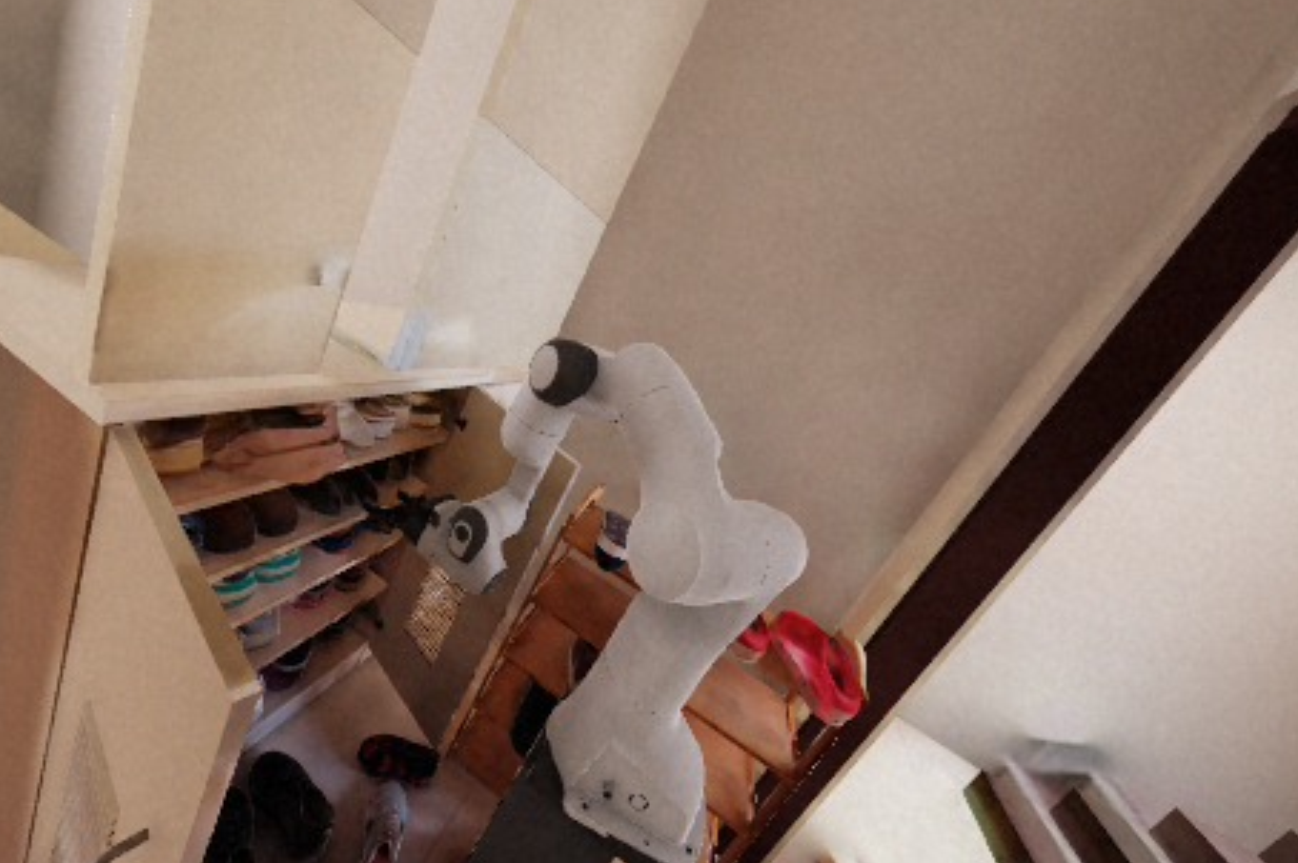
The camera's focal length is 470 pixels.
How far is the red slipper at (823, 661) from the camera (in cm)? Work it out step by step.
Actual size ≈ 11.2 cm
Edges: (794, 677), (843, 651)
Apparent size = √((843 - 794)² + (677 - 651)²) = 55 px
Distance = focal length × actual size / apparent size = 470 × 11.2 / 55 = 95.7 cm
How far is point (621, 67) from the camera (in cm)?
104.6
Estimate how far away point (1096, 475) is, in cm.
99.8
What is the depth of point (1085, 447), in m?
0.980
